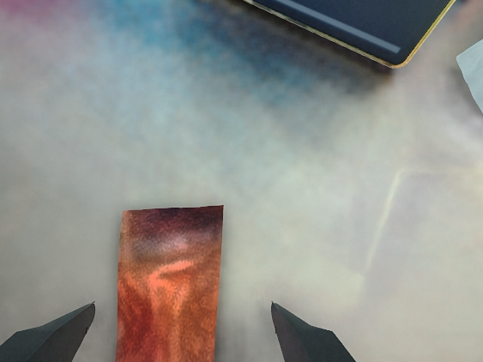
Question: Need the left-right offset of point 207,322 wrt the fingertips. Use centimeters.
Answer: The sideways correction needed to align the end effector with point 207,322 is 1.1 cm to the right.

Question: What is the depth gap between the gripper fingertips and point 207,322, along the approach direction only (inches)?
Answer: Along the gripper's pointing direction, point 207,322 lies ahead of the fingertips by 0.4 in.

